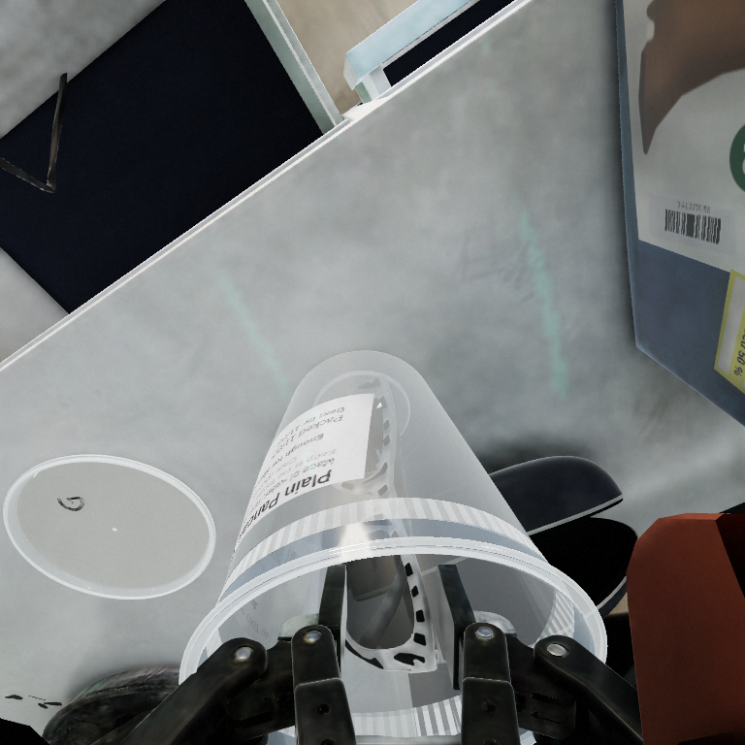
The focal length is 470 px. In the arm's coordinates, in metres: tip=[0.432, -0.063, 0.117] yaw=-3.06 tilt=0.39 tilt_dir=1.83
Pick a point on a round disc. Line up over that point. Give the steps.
Round disc: pixel (68, 535)
Spot straight below the gripper: (375, 446)
Gap right in the image ~ -0.179 m
Gap up in the image ~ -0.058 m
Image right, in the arm's axes = (cos(yaw), sin(yaw)) = (cos(-3.06), sin(-3.06)) = (-0.997, -0.082)
Image up, in the arm's axes = (-sin(yaw), cos(yaw)) = (0.082, -0.997)
Move = gap right * image right + gap up * image up = -0.179 * (-0.997, -0.082) + (-0.058) * (0.082, -0.997) = (0.174, 0.073) m
Goal = tip + move = (0.432, -0.063) + (0.174, 0.073) = (0.606, 0.010) m
Length of the move = sqrt(0.174**2 + 0.073**2) = 0.189 m
Already lined up (within 0.02 m)? 0.189 >= 0.02, so no
